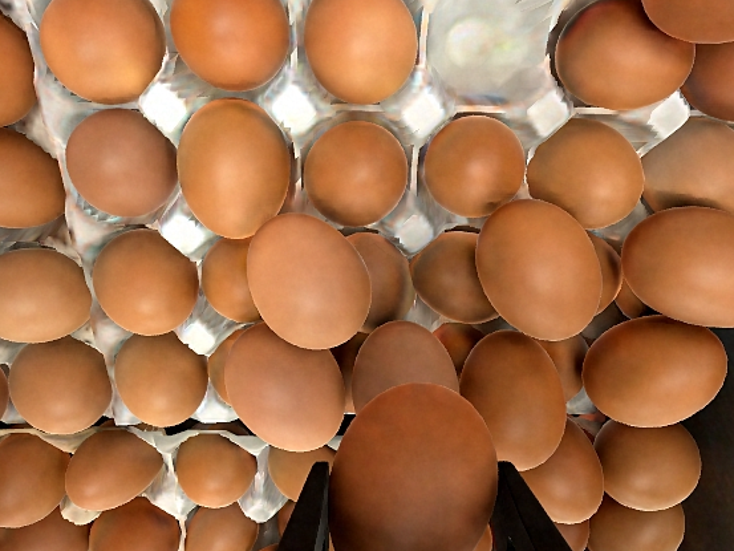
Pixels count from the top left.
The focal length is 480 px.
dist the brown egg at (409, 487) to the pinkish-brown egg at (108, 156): 154 millimetres
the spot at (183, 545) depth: 293 millimetres
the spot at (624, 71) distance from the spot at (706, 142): 55 millimetres
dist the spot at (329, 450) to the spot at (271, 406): 90 millimetres
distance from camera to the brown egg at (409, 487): 97 millimetres
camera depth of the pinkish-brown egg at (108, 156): 173 millimetres
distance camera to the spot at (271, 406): 180 millimetres
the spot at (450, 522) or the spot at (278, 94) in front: the spot at (450, 522)
